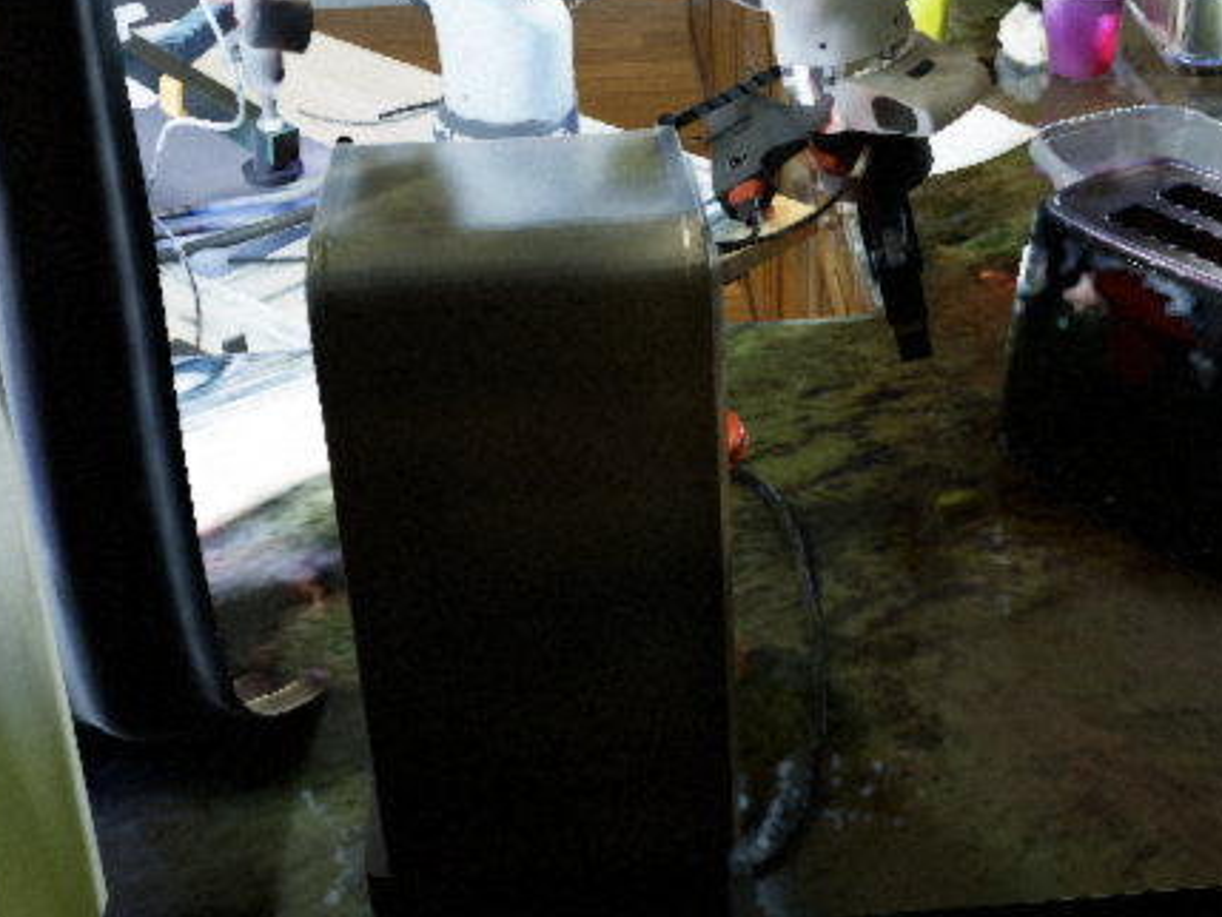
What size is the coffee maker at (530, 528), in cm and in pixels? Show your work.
Actual size ~ 38.9 cm
Edges: (503, 140), (557, 907)
Apparent size = sqrt((557 - 503)**2 + (907 - 140)**2) = 769 px
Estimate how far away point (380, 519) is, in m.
1.008
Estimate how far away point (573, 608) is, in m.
1.044
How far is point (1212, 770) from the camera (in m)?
1.220
